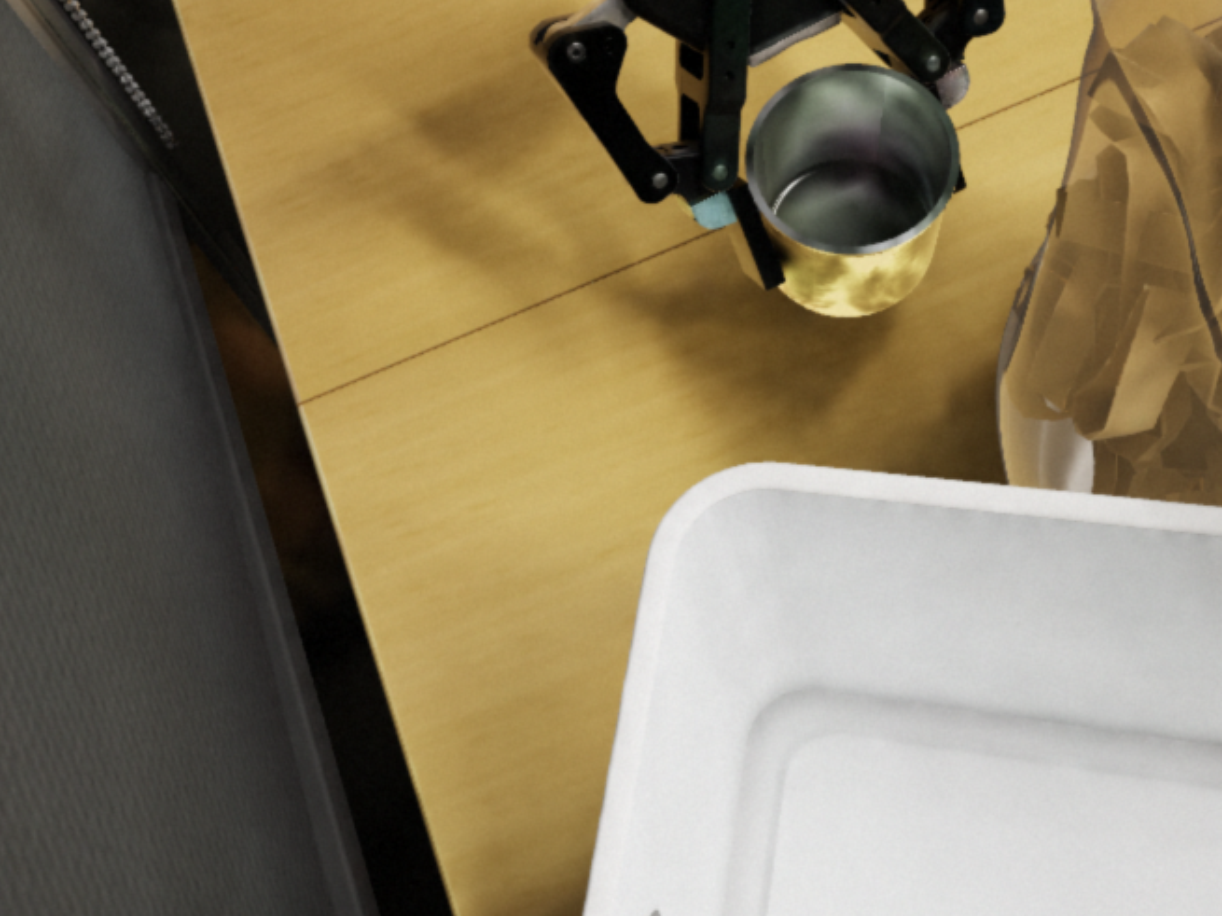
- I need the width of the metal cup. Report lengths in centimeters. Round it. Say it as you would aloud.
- Six centimetres
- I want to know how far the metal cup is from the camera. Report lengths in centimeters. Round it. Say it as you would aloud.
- Forty-nine centimetres
